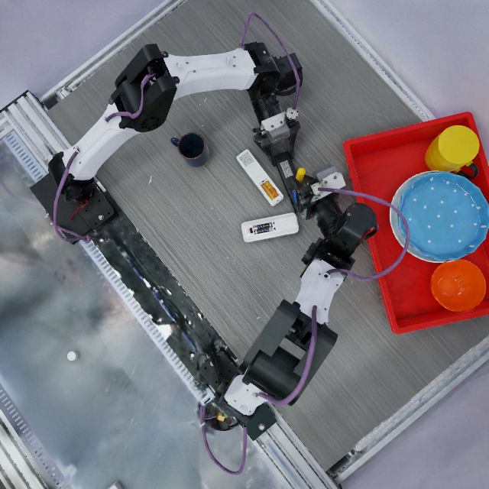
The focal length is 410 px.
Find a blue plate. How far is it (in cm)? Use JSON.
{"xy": [445, 212], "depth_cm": 90.6}
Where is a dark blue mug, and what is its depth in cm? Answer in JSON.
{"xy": [192, 152], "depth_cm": 100.2}
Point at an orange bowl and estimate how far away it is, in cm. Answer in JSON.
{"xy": [455, 295], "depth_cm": 92.2}
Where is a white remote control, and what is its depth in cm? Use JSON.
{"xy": [289, 226], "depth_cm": 95.1}
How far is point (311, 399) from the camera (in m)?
0.925
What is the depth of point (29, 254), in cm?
100.1
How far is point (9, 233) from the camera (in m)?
1.010
